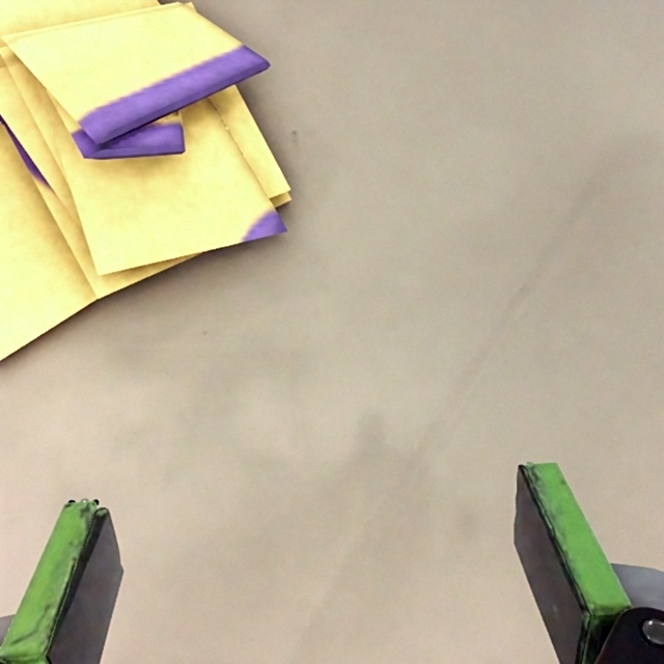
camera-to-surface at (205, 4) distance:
31 centimetres.
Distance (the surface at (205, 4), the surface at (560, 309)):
22 centimetres.
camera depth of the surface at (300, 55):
31 centimetres.
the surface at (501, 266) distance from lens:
32 centimetres.
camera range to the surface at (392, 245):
32 centimetres.
